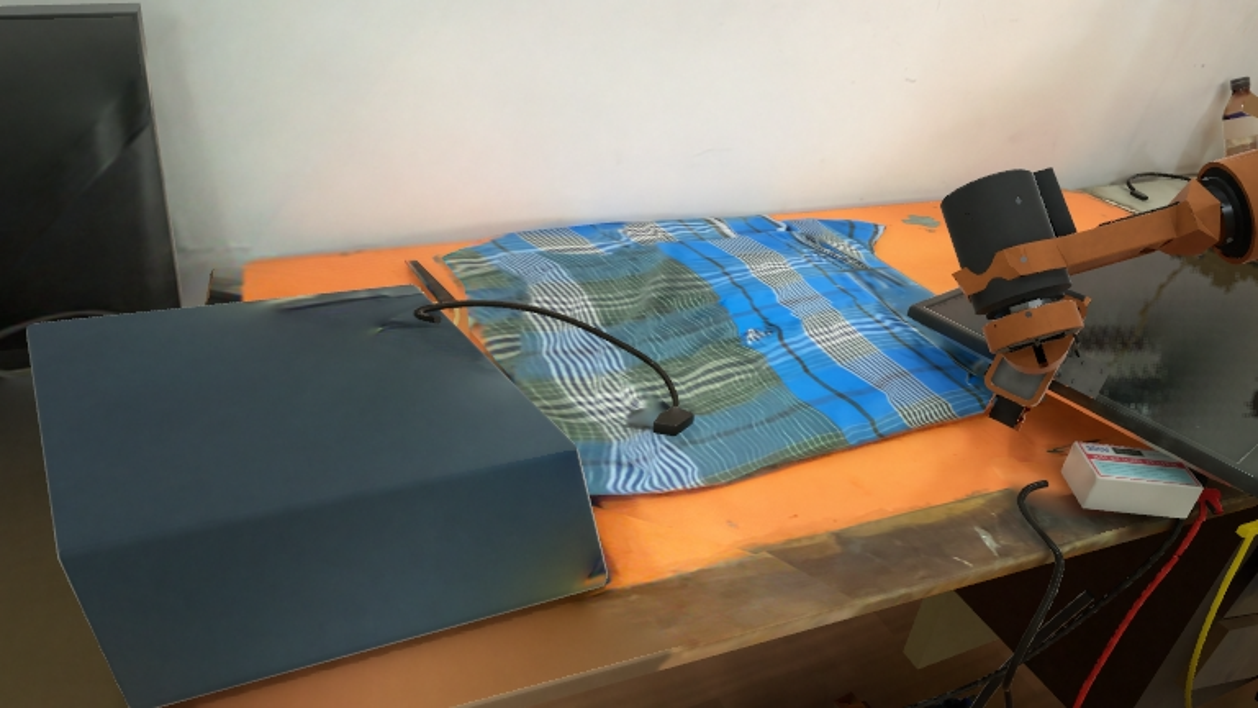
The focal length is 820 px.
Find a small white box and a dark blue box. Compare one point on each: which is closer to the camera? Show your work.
Small white box: pixel (1108, 469), depth ≈ 69.3 cm
Dark blue box: pixel (356, 430), depth ≈ 54.5 cm
Comparison: 54.5 < 69.3
Answer: dark blue box
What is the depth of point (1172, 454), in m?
0.685
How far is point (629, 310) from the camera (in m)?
0.928
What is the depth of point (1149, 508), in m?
0.697
